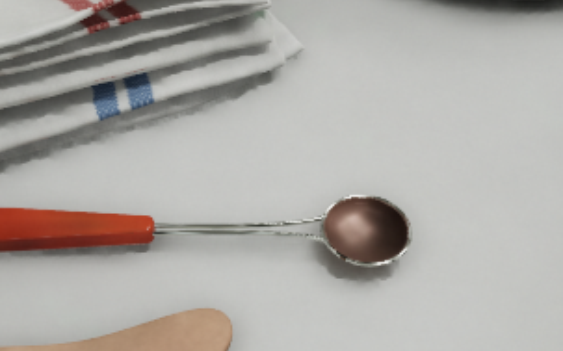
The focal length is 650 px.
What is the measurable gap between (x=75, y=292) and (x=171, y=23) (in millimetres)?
125

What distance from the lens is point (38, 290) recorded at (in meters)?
0.233

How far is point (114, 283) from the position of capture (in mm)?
236

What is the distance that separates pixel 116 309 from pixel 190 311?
26mm

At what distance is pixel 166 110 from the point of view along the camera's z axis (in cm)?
29.5

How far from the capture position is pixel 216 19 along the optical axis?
0.978 feet

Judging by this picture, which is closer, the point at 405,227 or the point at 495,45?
the point at 405,227

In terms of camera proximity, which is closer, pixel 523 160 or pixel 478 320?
pixel 478 320

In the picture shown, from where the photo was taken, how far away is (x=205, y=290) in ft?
0.774

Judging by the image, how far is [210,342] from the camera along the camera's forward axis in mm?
216

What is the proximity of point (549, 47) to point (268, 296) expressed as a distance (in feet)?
0.749

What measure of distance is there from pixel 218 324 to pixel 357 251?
6.1 centimetres

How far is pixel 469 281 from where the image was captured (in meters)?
0.245

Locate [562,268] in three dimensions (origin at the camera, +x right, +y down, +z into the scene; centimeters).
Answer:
(10.8, 3.6, 25.1)

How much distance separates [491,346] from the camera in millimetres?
226

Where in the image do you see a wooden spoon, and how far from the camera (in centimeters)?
[181, 338], 21.6 centimeters

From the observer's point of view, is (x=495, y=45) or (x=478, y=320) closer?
(x=478, y=320)

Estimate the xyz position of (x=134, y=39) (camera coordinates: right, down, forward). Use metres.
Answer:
(-0.062, -0.058, 0.278)
